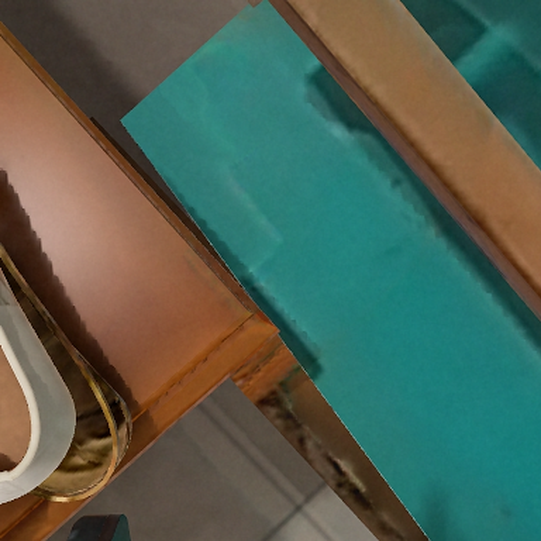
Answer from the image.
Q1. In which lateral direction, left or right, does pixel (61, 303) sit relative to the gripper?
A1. left

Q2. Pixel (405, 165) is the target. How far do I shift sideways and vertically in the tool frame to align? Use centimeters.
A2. 2.1 centimeters to the right / 10.5 centimeters down

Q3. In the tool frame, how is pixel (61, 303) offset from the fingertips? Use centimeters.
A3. 15.5 centimeters to the left / 10.8 centimeters down / 25.2 centimeters forward

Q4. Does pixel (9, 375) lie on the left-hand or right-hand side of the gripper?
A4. left

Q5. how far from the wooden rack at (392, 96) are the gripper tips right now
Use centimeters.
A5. 24.4 centimeters

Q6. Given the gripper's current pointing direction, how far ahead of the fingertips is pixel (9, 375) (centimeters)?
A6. 18.7 centimeters

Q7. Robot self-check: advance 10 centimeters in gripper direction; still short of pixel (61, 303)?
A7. yes

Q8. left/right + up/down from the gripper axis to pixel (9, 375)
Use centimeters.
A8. 15.6 centimeters to the left / 10.5 centimeters down

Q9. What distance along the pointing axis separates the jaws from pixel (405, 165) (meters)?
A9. 0.436 meters

